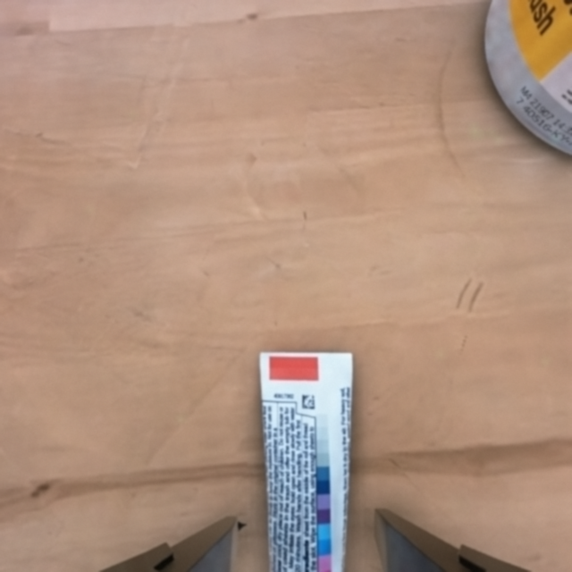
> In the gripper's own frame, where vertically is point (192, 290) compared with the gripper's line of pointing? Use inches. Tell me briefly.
3.2 in up relative to the gripper axis.
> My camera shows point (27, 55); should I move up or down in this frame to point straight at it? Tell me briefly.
Shift up, then it points at point (27, 55).
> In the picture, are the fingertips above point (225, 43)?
No.
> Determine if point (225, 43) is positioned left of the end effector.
Yes
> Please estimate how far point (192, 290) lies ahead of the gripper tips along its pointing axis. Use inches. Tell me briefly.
Point (192, 290) is 0.4 in ahead.
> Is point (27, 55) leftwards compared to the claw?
Yes
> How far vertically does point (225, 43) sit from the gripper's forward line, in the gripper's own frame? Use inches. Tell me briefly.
Around 7.6 in up, I think.
